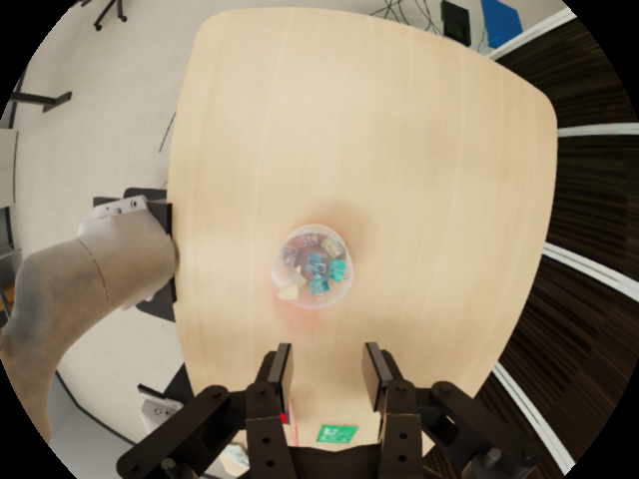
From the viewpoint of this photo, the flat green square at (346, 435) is 434 mm away.
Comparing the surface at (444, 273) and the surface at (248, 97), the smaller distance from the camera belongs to the surface at (248, 97).
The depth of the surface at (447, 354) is 377 mm.
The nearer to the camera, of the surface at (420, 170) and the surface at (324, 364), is the surface at (420, 170).
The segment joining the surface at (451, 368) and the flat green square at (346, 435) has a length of 302 mm.
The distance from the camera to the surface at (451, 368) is 387 mm.
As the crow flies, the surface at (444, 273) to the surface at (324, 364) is 257 mm.
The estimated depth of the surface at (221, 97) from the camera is 274 mm.
